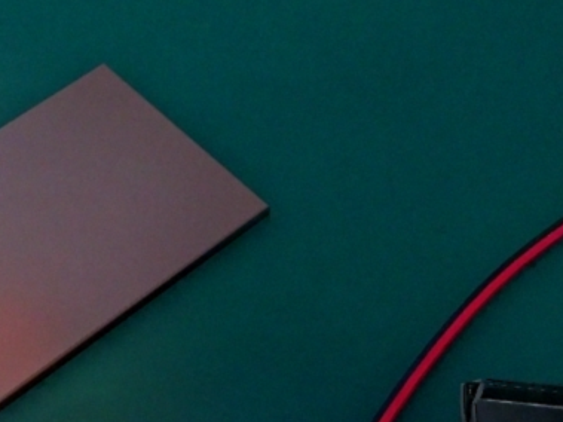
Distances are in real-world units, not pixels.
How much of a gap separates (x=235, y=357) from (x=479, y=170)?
7.8 cm

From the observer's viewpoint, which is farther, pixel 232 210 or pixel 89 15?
pixel 89 15

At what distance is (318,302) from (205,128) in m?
0.056

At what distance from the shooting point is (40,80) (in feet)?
1.086

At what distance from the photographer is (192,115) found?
1.072ft

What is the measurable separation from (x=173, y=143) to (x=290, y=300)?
0.049m

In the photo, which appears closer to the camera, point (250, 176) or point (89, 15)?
point (250, 176)

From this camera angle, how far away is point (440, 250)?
1.004 ft

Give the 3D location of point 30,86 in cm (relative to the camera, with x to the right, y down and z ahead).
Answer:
(-6.2, -3.1, 33.0)

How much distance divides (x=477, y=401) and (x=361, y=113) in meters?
0.237

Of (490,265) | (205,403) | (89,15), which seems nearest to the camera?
(205,403)

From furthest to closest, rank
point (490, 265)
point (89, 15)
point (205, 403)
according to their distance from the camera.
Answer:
point (89, 15) > point (490, 265) > point (205, 403)

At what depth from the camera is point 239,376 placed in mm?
283

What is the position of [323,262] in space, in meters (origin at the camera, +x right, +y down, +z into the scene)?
(0.009, 0.011, 0.302)

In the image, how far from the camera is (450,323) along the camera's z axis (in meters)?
0.292

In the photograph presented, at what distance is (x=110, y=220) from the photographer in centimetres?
30.1

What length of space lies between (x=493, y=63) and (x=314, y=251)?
7.6cm

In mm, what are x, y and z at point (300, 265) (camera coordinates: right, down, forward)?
(4, 12, 301)

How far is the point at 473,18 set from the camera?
351 mm

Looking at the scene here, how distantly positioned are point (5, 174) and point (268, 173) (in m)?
0.062

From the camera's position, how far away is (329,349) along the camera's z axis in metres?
0.289

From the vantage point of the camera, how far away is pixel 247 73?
0.336 metres
